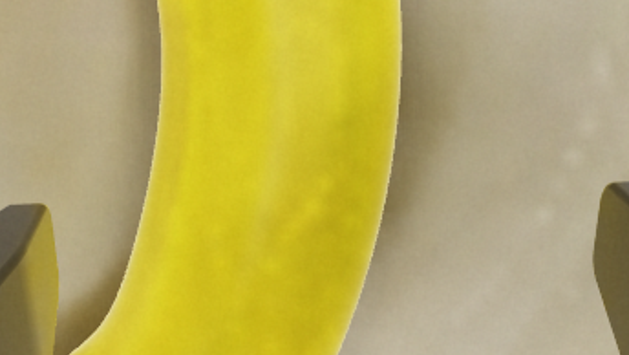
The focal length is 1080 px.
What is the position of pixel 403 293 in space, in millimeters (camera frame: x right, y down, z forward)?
(15, 21, 195)

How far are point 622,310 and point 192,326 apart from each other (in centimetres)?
6.5

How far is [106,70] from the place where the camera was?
18.1 centimetres

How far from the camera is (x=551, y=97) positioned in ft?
0.615

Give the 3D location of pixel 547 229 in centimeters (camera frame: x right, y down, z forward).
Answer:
(4.0, 0.9, 19.3)

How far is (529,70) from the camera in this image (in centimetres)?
18.6

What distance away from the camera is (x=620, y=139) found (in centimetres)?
19.0

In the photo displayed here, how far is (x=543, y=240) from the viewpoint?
194mm

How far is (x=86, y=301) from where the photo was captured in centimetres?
19.1

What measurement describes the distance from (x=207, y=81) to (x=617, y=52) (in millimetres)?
75

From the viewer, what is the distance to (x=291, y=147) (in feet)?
0.483

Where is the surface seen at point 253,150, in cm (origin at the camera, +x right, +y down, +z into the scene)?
(-0.8, -0.4, 14.7)

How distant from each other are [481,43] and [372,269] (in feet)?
0.142

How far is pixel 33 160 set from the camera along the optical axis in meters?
0.184

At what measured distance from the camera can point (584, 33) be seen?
185 millimetres
